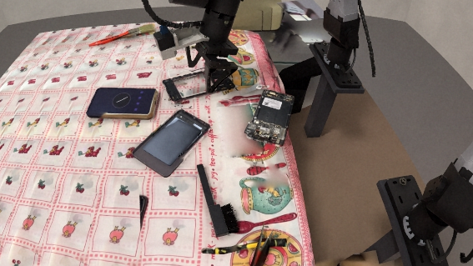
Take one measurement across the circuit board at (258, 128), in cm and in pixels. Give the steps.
Real span: about 6.4 cm
Opposite edges: (247, 125), (279, 134)
Span in the image = sqrt((279 - 247)^2 + (134 - 125)^2) = 33 px
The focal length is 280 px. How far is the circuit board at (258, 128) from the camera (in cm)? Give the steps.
Depth = focal length * real span / span in the image = 280 * 6.4 / 33 = 54.3 cm
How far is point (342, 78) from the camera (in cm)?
59.8
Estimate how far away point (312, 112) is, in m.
0.78
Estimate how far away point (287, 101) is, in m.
0.57
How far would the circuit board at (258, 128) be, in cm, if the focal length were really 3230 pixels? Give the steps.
Depth = focal length * real span / span in the image = 3230 * 6.4 / 33 = 626.4 cm
